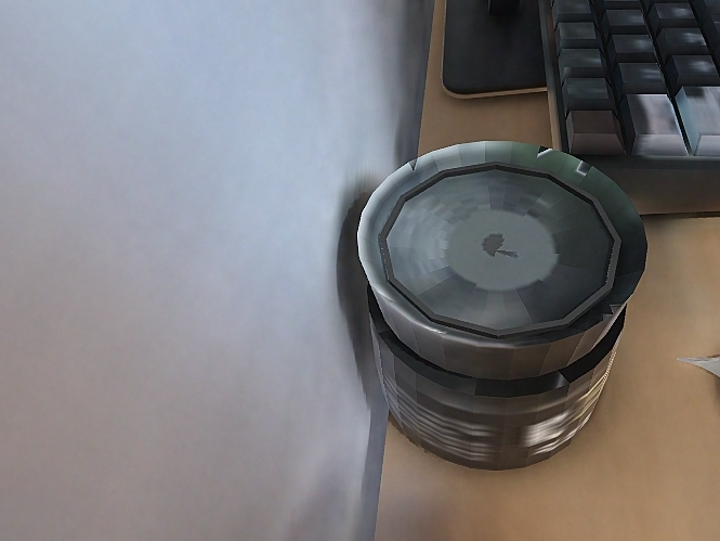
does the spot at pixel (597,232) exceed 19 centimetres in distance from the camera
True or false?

false

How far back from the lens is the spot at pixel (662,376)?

17.9 centimetres

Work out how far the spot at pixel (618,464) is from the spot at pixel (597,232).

6.6 centimetres

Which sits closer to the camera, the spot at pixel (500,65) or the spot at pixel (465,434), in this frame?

the spot at pixel (465,434)

